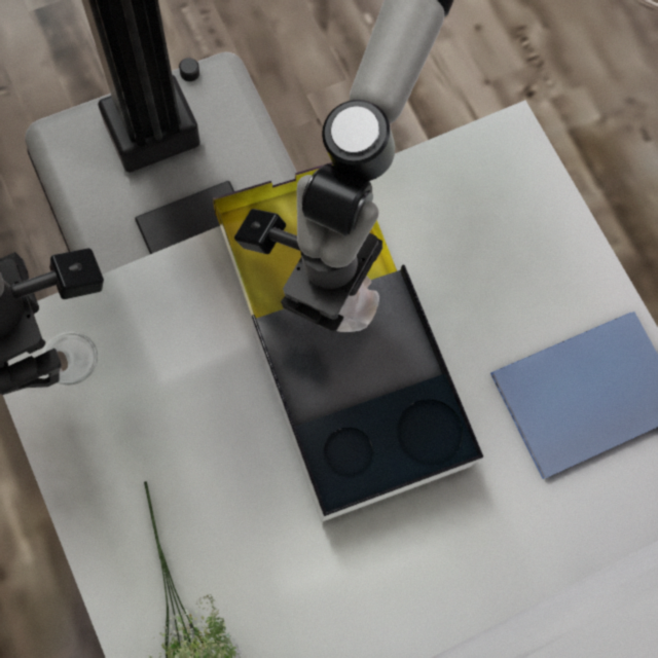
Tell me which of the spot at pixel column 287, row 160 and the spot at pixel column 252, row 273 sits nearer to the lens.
the spot at pixel column 252, row 273
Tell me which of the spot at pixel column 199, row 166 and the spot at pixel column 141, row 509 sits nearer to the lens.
the spot at pixel column 141, row 509
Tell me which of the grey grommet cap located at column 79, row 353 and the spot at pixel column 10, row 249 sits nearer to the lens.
the grey grommet cap located at column 79, row 353
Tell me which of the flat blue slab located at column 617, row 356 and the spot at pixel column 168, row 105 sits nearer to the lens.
the flat blue slab located at column 617, row 356
